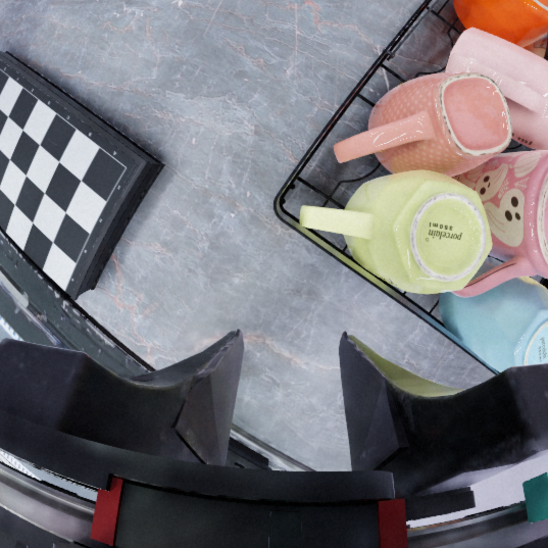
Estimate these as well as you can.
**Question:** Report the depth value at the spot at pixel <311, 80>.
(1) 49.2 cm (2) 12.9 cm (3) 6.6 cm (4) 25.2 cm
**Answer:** (4) 25.2 cm

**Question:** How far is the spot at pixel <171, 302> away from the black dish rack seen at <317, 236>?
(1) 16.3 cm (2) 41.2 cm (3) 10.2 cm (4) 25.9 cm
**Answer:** (1) 16.3 cm

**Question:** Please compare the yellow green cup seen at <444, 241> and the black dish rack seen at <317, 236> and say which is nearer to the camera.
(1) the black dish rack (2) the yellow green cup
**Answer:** (2) the yellow green cup

